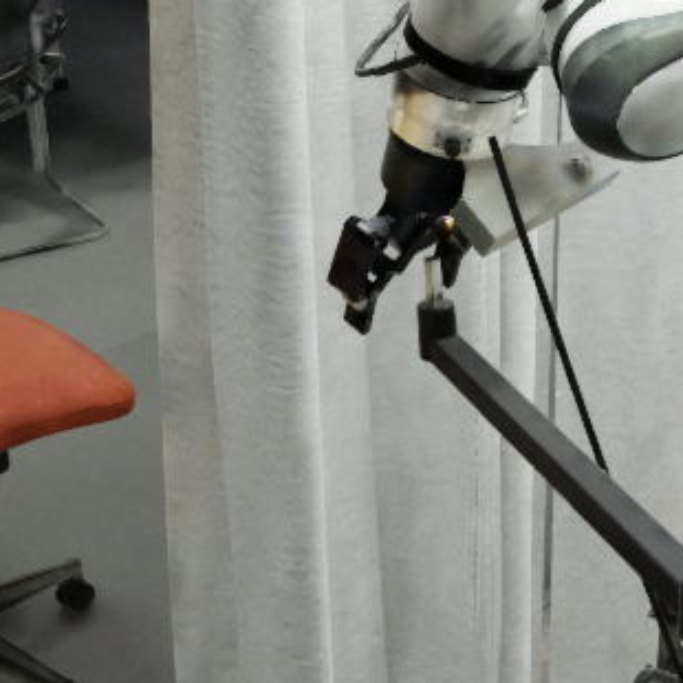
### Does the spot at pixel x=329, y=369 or the spot at pixel x=521, y=432 sit farther from the camera?
the spot at pixel x=329, y=369

### Does the spot at pixel x=170, y=428 or the spot at pixel x=366, y=655 sit farther from the camera?
the spot at pixel x=366, y=655

### Does the spot at pixel x=679, y=335 or the spot at pixel x=9, y=351 sit farther from the camera?
the spot at pixel x=9, y=351

### what is distance of the spot at pixel x=197, y=274 to the camera
1.16 m

### If you measured straight from the spot at pixel x=197, y=274 to the spot at pixel x=679, y=335 with a ruler, what would you get?
0.65 m

